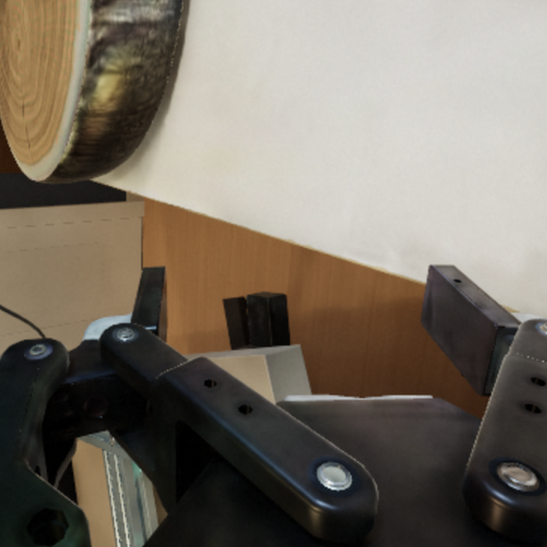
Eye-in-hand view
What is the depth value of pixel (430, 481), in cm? approx. 8.7 cm
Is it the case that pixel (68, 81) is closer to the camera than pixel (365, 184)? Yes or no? no
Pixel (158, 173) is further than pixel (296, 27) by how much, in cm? approx. 14.4 cm
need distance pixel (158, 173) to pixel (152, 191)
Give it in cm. approx. 2.1 cm
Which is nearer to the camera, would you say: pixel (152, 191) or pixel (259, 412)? pixel (259, 412)
